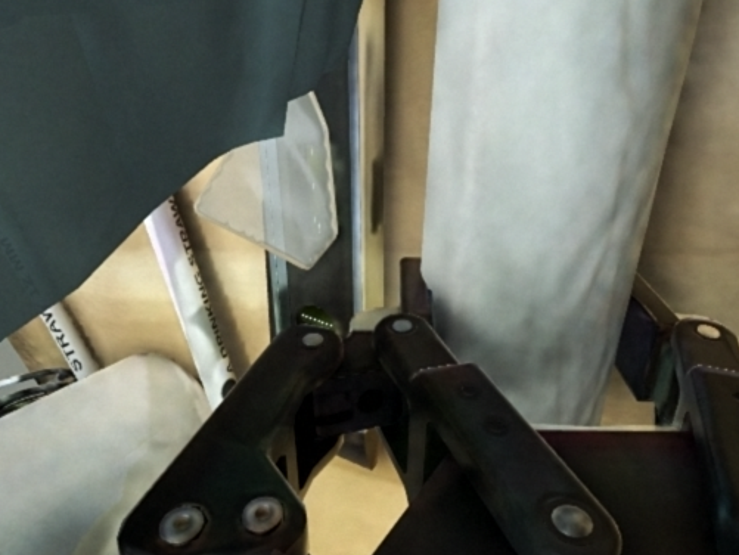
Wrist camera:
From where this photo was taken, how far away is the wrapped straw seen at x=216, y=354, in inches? 9.9 inches
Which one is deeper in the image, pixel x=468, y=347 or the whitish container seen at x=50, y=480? the whitish container seen at x=50, y=480
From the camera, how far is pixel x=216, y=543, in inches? 2.8 inches
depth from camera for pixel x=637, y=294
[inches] 5.5 inches
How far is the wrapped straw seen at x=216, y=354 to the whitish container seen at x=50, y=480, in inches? 3.0 inches
